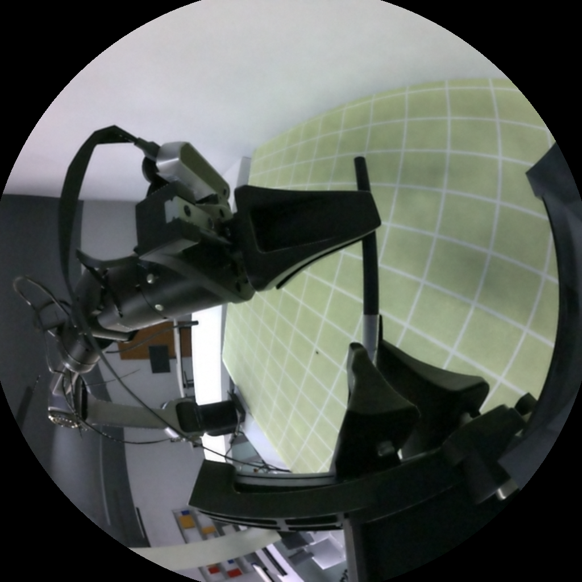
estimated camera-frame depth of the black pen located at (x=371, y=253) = 108 millimeters
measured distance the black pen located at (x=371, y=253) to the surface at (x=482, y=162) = 132 millimeters
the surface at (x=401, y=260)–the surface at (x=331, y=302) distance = 95 millimeters
